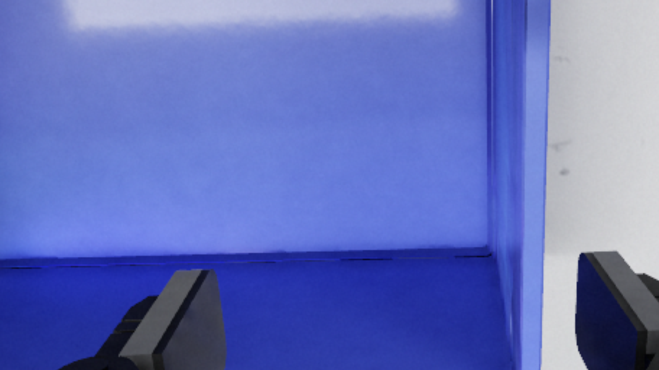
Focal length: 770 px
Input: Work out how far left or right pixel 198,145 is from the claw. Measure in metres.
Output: About 0.127 metres left.
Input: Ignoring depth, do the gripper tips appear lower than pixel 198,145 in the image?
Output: Yes.
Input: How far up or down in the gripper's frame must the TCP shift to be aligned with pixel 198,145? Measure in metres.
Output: Shift 0.051 metres down.
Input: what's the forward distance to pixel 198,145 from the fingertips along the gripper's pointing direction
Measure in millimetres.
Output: 360 millimetres.
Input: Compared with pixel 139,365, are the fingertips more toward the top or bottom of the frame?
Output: The fingertips are nearer the top of the frame than pixel 139,365.
